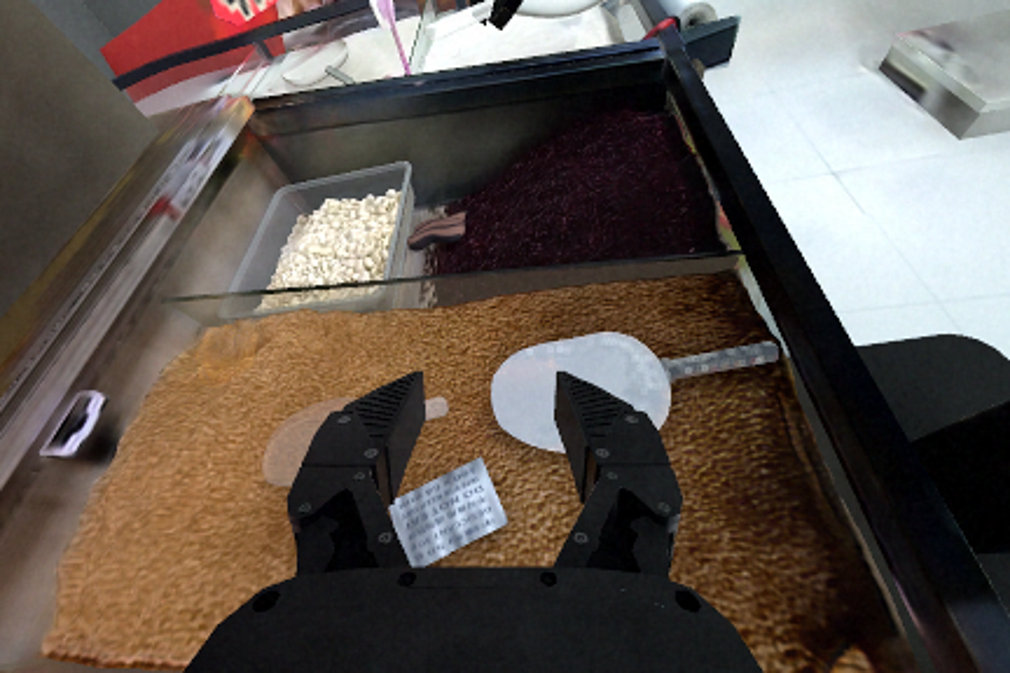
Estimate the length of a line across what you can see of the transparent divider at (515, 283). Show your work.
Physical size ~ 73.2 cm
Edge pixels: (182, 312), (735, 265)
Size in pixels = sqrt((735 - 182)**2 + (312 - 265)**2) = 555 px
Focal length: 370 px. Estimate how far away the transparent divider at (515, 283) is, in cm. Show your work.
Depth = focal length * physical size / size in pixels = 370 * 73.2 / 555 = 48.8 cm
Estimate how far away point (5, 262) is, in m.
0.46
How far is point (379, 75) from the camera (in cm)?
99.7
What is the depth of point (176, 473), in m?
0.41
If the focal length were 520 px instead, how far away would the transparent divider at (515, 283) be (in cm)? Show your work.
Depth = focal length * physical size / size in pixels = 520 * 73.2 / 555 = 68.6 cm
